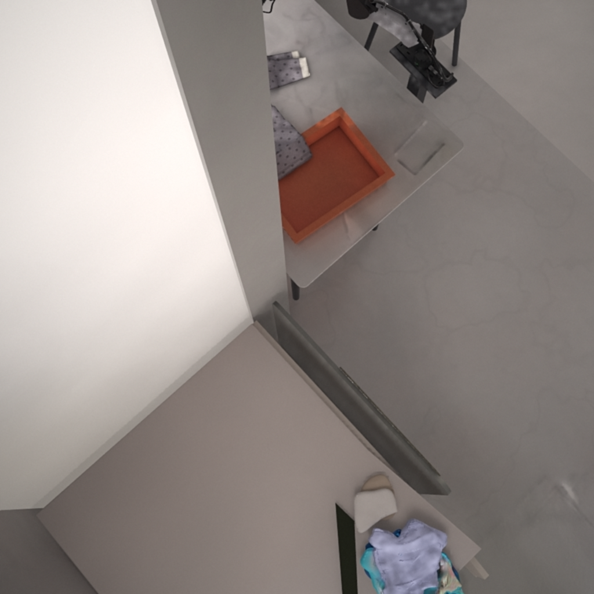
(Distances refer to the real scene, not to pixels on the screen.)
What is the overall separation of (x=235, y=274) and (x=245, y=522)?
0.790 m

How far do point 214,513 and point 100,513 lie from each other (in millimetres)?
343

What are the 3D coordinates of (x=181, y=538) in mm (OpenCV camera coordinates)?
(-340, 712, 2383)

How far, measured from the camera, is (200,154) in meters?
1.343

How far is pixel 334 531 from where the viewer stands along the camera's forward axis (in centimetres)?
238.3

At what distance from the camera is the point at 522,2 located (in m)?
3.519

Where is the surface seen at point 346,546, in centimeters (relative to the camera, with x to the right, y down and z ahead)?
(14.4, 72.9, 236.1)

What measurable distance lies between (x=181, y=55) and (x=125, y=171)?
0.232 m

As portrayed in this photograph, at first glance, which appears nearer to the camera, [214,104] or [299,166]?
[214,104]

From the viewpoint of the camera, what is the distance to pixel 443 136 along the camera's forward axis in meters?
2.574

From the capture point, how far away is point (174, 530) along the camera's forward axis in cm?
238.9

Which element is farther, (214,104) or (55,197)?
(214,104)

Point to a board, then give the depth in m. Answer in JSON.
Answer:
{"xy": [413, 461], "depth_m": 2.494}

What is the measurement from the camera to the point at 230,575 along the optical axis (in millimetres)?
2357

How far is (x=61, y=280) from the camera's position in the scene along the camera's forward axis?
134.3 cm

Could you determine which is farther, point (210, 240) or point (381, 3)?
point (381, 3)

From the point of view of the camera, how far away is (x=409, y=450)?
7.886ft

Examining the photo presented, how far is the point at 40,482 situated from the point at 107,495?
0.217m
